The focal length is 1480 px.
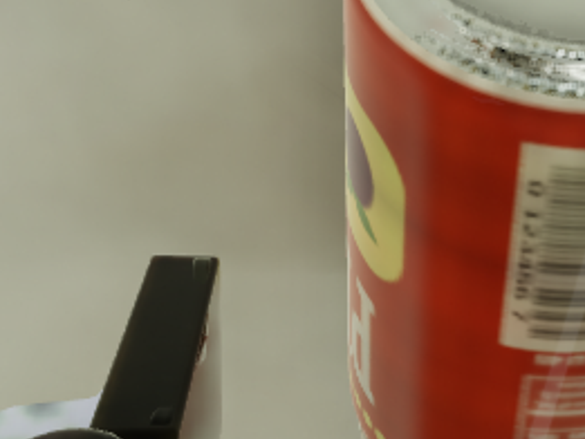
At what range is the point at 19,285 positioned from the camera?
274 mm

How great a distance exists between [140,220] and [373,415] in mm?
60

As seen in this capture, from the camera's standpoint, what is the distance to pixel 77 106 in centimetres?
23.8

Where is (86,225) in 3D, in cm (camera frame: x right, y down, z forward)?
(-3.6, 0.1, 26.0)

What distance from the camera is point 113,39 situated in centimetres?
22.7

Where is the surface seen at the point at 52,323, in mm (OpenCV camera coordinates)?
(-45, 19, 283)

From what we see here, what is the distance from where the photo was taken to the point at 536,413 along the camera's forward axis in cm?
19.8

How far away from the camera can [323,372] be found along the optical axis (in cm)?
29.1

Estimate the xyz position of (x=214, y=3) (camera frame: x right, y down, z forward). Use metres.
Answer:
(-0.012, -0.032, 0.221)

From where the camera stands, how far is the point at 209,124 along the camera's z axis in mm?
240

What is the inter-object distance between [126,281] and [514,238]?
0.376 feet

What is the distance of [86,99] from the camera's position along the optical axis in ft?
0.778

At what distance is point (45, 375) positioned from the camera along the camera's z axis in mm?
295

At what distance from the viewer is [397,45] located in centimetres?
16.3

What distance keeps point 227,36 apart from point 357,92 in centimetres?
5.1

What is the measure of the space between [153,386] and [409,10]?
5.6 cm

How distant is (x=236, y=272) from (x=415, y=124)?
10.5 centimetres

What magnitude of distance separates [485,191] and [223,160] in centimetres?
8.5
